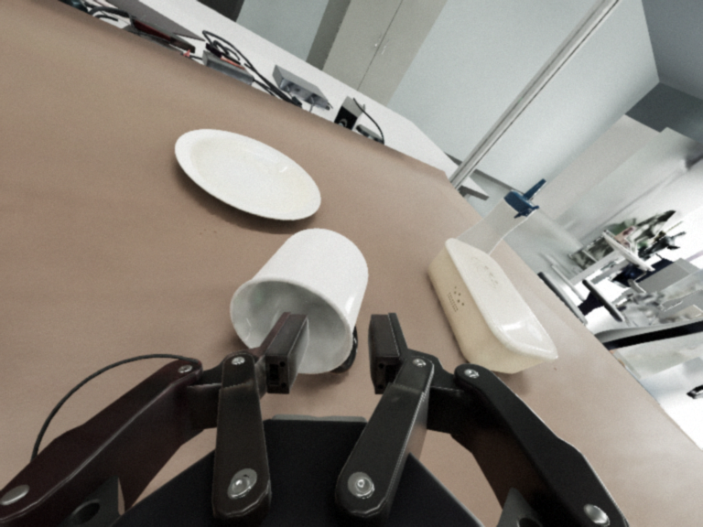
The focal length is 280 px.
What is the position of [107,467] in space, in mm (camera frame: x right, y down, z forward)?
(-66, 55, 76)

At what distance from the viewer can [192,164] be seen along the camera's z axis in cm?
32.1

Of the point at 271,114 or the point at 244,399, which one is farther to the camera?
the point at 271,114

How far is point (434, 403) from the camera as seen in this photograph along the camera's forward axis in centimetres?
10.5

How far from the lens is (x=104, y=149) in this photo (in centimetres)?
29.0

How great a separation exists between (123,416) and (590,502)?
0.12 m

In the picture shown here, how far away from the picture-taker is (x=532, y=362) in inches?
13.69

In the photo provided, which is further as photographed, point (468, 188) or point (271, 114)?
point (468, 188)

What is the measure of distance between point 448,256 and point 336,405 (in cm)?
27.8

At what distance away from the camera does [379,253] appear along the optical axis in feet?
1.41

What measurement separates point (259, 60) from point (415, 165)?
596 millimetres

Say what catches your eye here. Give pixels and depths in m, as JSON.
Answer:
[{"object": "white plate", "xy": [252, 173], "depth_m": 0.388}, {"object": "cream lidded food box", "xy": [465, 331], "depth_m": 0.359}, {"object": "translucent sauce bottle", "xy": [481, 233], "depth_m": 0.523}]

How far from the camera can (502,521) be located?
0.07 metres

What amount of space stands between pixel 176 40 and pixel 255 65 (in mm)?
322

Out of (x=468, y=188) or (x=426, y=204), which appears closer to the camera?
(x=426, y=204)

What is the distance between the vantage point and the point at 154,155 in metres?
0.32

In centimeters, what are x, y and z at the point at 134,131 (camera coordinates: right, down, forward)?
(-25.8, -15.7, 33.3)

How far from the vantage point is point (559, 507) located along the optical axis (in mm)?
61
